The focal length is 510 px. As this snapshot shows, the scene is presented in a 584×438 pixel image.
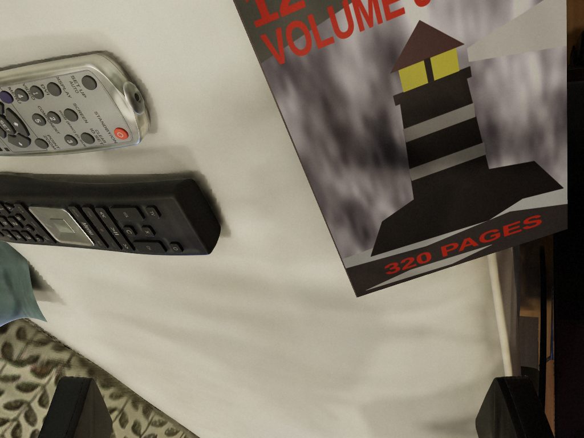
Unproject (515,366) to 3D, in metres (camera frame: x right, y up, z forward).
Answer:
(0.179, -0.118, 0.410)

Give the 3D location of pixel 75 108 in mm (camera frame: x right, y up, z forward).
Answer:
(-102, 52, 243)

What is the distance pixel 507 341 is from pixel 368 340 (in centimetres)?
9.0

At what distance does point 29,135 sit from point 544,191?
0.824ft

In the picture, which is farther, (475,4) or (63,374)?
(63,374)

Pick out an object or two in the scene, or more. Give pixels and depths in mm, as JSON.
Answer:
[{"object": "grey remote", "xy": [61, 102], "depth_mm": 243}, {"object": "black remote", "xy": [178, 210], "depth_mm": 261}]

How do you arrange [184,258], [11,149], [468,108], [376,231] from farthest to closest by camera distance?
[184,258] → [11,149] → [376,231] → [468,108]

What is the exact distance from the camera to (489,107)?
193 mm

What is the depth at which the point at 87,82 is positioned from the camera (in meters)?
0.229

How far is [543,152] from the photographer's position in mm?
208

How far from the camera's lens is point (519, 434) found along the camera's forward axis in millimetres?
99

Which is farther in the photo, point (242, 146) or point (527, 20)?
point (242, 146)

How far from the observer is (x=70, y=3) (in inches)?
8.68

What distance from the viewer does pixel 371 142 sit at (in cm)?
19.8

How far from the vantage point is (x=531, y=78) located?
7.36 inches

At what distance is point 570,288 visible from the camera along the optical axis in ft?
2.007

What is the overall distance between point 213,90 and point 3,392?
0.463 meters

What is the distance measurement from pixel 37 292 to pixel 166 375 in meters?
0.150
